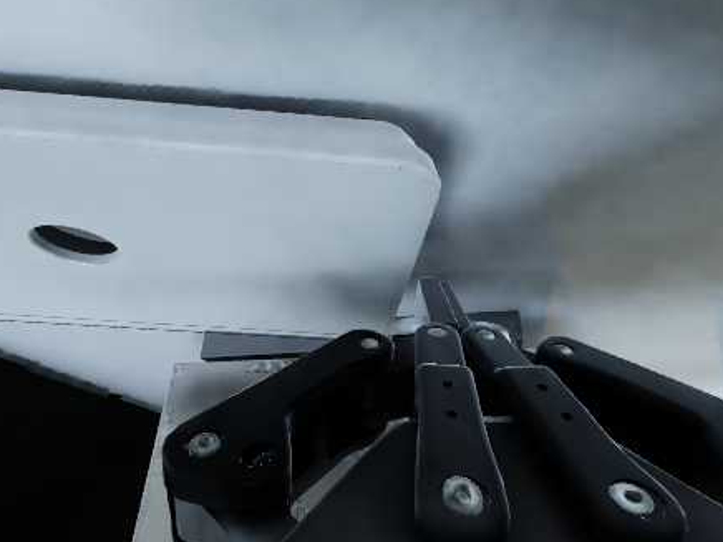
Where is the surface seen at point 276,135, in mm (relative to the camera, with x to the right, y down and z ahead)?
(-16, -25, 88)

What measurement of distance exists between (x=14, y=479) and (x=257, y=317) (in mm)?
243

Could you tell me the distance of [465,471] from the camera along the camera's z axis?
0.246 ft

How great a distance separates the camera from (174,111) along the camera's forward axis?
0.092 meters

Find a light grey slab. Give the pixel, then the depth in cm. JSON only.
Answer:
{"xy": [221, 123], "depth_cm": 9.1}

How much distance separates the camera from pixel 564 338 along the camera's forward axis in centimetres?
12.6

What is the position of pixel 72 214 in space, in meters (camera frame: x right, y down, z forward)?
(-0.064, -0.013, 0.106)

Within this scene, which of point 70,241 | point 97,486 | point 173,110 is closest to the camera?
point 173,110

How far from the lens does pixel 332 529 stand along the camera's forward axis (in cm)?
7.3

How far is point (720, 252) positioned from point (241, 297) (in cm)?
15.6

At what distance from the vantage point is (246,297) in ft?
0.471

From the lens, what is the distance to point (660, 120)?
0.109 meters

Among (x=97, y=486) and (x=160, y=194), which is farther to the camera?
(x=97, y=486)

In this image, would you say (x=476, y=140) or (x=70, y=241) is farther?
(x=70, y=241)

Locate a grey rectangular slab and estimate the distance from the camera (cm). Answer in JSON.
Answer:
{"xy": [194, 251], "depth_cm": 11.9}

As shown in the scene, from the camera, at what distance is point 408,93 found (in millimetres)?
105

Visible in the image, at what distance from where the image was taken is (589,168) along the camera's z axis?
0.125 meters

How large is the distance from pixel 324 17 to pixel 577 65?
52mm

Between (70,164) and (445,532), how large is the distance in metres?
0.090
